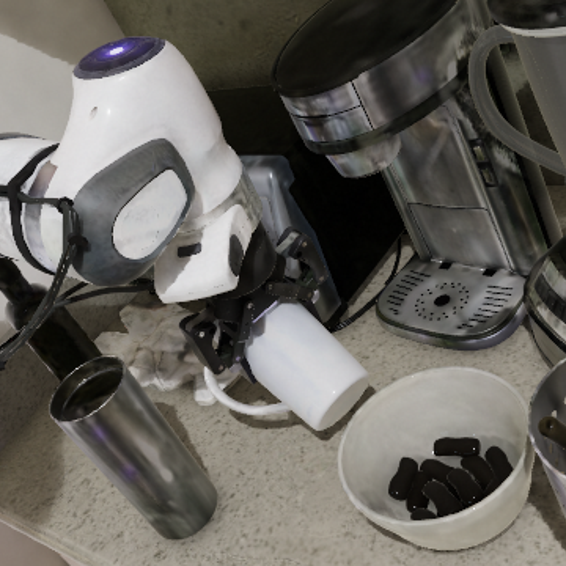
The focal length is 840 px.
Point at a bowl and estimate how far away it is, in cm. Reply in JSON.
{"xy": [480, 393], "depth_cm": 70.0}
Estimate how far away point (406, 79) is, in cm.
67.9
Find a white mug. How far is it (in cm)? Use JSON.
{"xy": [285, 362], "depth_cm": 75.9}
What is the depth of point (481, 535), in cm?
62.7
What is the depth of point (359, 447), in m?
0.71
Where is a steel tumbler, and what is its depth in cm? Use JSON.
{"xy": [173, 488], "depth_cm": 77.9}
